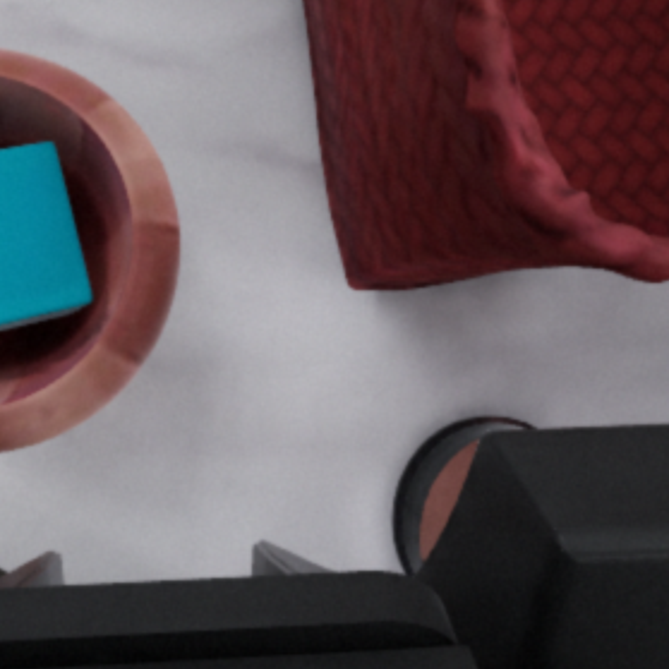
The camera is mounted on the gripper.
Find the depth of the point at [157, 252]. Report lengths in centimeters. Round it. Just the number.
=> 17
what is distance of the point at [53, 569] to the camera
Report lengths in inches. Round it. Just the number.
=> 6
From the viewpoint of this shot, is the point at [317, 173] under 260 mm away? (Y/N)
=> N
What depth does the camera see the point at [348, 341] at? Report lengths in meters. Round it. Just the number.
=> 0.34
